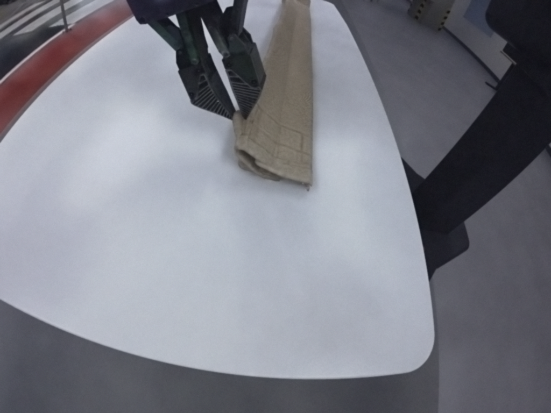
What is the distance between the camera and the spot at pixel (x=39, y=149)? 24.2 cm
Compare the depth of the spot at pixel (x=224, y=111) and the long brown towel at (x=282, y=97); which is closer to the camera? the spot at pixel (x=224, y=111)
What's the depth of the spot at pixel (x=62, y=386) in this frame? 61.0 cm
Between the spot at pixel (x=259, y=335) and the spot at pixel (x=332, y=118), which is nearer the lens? the spot at pixel (x=259, y=335)
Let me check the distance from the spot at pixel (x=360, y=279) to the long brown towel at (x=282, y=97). 24.5 cm
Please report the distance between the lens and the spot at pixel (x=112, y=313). 17.7 cm
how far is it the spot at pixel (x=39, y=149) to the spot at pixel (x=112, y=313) 24.2 cm
